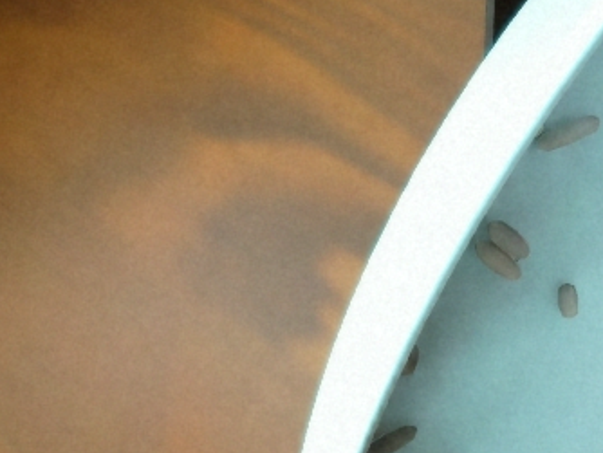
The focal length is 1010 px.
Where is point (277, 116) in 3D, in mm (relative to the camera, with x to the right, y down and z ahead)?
(-8, -37, 340)

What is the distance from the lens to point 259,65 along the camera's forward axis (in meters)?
0.34

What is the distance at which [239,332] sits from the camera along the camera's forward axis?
1.193 feet

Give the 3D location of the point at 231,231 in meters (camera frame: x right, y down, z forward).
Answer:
(-0.025, 0.002, 0.358)

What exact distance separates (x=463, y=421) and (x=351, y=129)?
23.1 cm

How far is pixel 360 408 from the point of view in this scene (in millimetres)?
69

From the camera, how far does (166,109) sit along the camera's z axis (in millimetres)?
366

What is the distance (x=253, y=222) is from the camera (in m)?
0.35

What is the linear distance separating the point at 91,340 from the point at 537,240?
333 mm

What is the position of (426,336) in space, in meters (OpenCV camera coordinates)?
(0.012, 0.010, 0.094)

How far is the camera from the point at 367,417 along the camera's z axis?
6.8 centimetres

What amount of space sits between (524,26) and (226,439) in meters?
0.32

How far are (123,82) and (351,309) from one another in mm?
307

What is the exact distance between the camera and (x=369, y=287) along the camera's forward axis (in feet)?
0.26

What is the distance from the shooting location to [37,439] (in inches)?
17.11

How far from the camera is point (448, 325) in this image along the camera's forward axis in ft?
0.31
